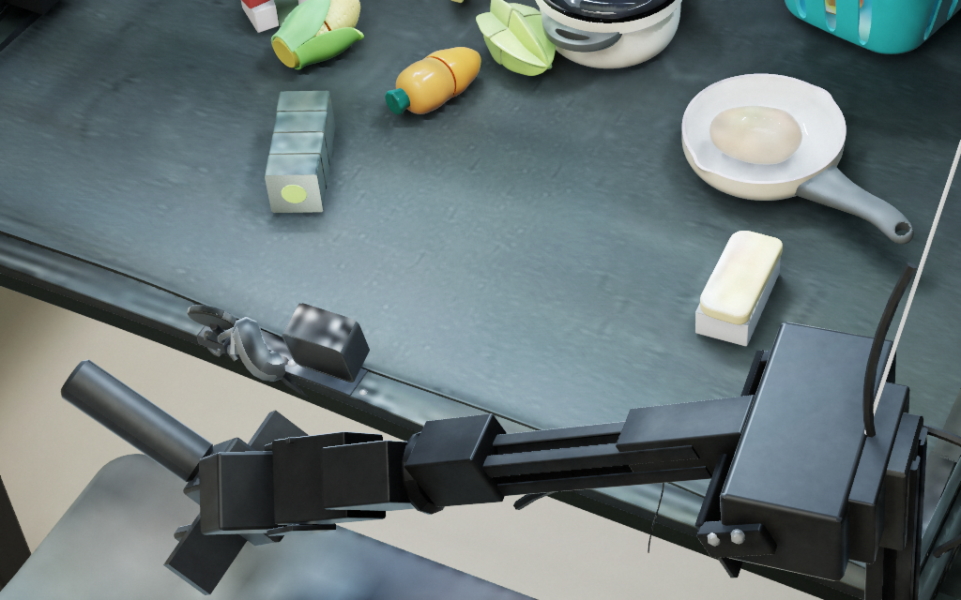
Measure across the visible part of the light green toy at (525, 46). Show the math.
Physical span ≈ 4.9 cm
Endpoints: (510, 16), (539, 73)
Span in pixels = sqrt((539 - 510)^2 + (73 - 16)^2) = 64 px
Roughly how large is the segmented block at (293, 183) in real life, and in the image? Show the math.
Physical span ≈ 4.3 cm
Endpoints: (266, 184), (324, 182)
Span in pixels = sqrt((324 - 266)^2 + (184 - 182)^2) = 58 px
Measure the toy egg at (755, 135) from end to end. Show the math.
Physical span ≈ 6.6 cm
Endpoints: (709, 135), (802, 135)
Span in pixels = 802 - 709 = 93 px
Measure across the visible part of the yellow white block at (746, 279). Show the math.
Physical span ≈ 3.6 cm
Endpoints: (717, 264), (764, 288)
Span in pixels = sqrt((764 - 717)^2 + (288 - 264)^2) = 53 px
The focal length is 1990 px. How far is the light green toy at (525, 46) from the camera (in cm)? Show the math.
Depth = focal length * physical span / span in pixels = 1990 * 4.9 / 64 = 152.4 cm
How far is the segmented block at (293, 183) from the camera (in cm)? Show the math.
Depth = focal length * physical span / span in pixels = 1990 * 4.3 / 58 = 147.5 cm
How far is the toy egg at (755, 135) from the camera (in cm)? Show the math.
Depth = focal length * physical span / span in pixels = 1990 * 6.6 / 93 = 141.2 cm
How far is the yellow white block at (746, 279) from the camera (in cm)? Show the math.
Depth = focal length * physical span / span in pixels = 1990 * 3.6 / 53 = 135.2 cm
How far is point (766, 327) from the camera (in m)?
1.332
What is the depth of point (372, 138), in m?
1.486
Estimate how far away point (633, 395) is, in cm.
130.0
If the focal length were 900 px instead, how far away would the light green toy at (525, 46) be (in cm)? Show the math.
Depth = focal length * physical span / span in pixels = 900 * 4.9 / 64 = 68.9 cm
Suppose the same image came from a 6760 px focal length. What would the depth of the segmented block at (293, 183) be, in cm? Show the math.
Depth = focal length * physical span / span in pixels = 6760 * 4.3 / 58 = 501.2 cm
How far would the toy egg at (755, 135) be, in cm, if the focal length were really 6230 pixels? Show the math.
Depth = focal length * physical span / span in pixels = 6230 * 6.6 / 93 = 442.1 cm
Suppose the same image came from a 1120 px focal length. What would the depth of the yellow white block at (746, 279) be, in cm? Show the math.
Depth = focal length * physical span / span in pixels = 1120 * 3.6 / 53 = 76.1 cm
